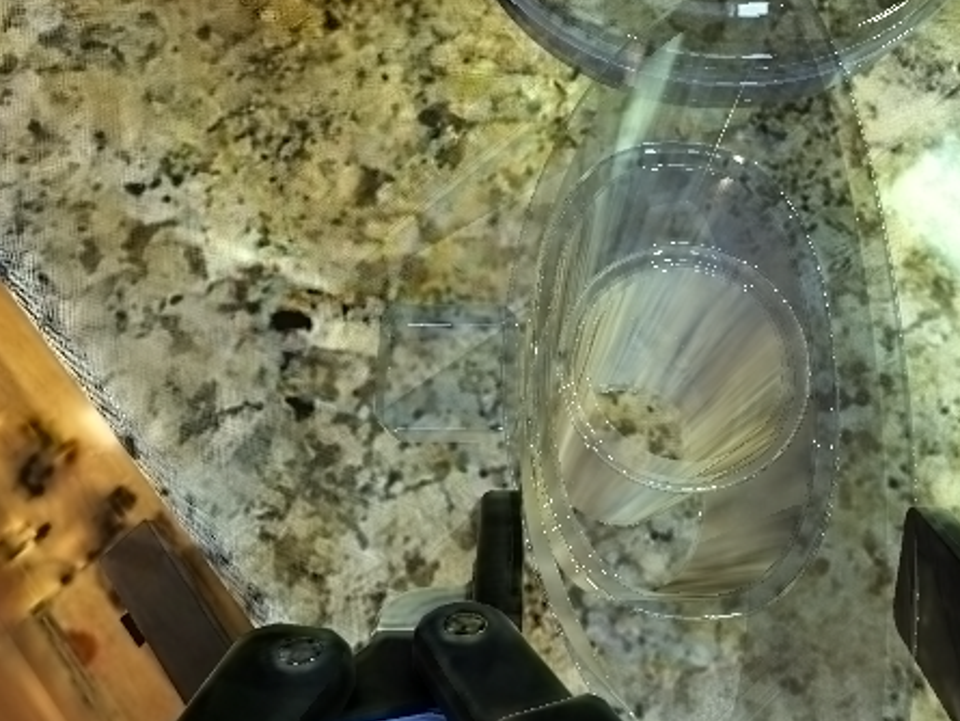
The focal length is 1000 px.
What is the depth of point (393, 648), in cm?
12.1
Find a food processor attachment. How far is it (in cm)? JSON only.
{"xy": [762, 376], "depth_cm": 17.7}
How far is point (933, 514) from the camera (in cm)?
15.6
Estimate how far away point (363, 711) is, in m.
0.110
